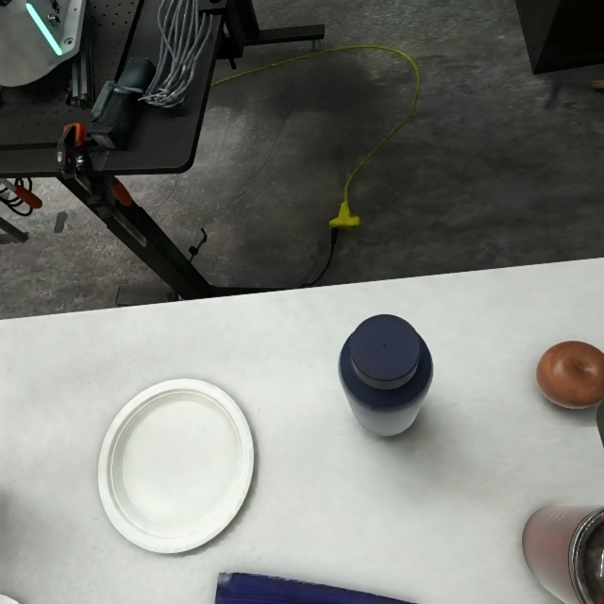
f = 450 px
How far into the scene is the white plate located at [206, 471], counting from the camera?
49.8 centimetres
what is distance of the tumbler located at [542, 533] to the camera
37.4 centimetres
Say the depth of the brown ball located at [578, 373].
42.5 centimetres
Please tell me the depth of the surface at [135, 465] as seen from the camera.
51.3 centimetres
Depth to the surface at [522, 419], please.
46.6 centimetres
